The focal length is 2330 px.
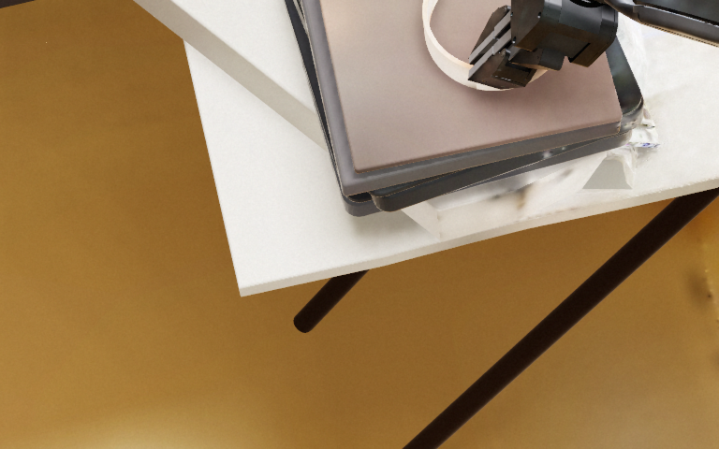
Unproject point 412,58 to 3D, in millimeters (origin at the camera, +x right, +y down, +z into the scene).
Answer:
(37, -116, 1623)

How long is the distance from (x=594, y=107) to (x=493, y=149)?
0.246ft

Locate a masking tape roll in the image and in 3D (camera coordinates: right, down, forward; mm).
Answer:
[450,69], at (63, -107, 1602)

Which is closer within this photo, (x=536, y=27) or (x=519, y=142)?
(x=536, y=27)

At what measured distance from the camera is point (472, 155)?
1599 mm

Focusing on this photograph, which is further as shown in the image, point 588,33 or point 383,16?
point 383,16

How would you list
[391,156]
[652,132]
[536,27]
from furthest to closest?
[652,132]
[391,156]
[536,27]

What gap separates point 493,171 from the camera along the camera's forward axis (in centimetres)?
163.9

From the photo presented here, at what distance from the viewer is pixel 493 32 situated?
5.118 ft

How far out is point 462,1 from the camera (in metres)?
1.643

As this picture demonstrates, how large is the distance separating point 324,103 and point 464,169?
109 mm

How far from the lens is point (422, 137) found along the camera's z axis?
5.228 feet

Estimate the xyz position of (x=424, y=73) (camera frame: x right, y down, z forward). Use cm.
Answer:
(4.5, -10.5, 161.7)

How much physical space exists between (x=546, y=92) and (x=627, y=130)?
0.277ft

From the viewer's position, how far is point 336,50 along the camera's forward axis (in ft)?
5.348

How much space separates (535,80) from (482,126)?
0.170 feet

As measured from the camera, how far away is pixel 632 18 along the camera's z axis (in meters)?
1.336

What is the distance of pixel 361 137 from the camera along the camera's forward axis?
1596 mm
